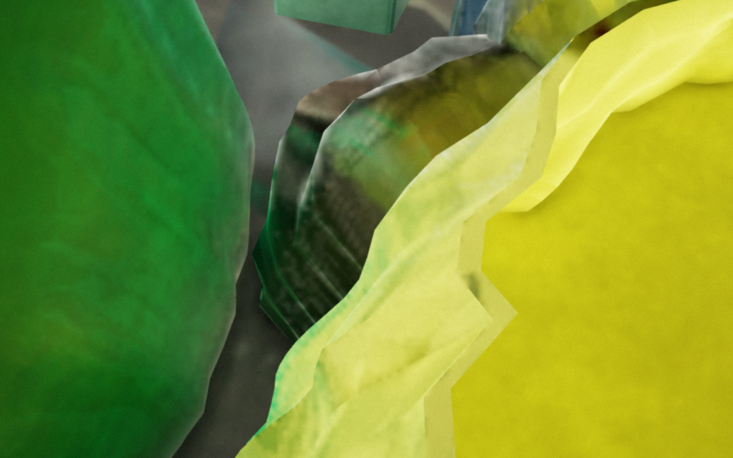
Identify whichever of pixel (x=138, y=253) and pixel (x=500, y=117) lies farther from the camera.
Pixel (x=138, y=253) is farther.
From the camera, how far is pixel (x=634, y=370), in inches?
11.1 inches from the camera.
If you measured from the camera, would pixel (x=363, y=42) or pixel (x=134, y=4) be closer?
Pixel (x=134, y=4), it seems.
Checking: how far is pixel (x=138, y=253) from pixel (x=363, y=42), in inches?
The distance is about 11.4 inches.
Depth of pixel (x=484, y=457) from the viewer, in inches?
It's roughly 10.4 inches from the lens.
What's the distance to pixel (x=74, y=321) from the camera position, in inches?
About 10.2 inches from the camera.
